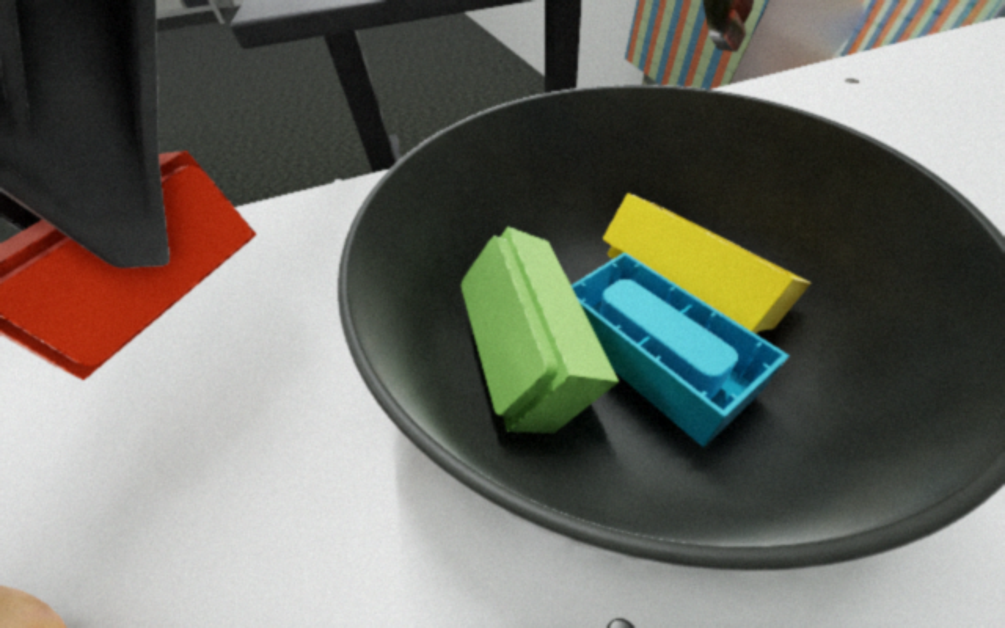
Operator: What distance separates the yellow building block at [707, 273] from the camera? Give it in cm.
Robot: 13.6
Operator: In the real world, how long is the green building block at [544, 369]? Give it in cm.
Robot: 6.5
Operator: What gripper opening do I need for the yellow building block at [707, 273]? Give it in cm.
Robot: 2.0
Operator: In the actual world, the yellow building block at [707, 273] is how far from the green building block at [544, 369]? Give it in cm.
Robot: 6.9
Operator: Hey, how wide's the green building block at [544, 369]? Give it in cm.
Robot: 3.7
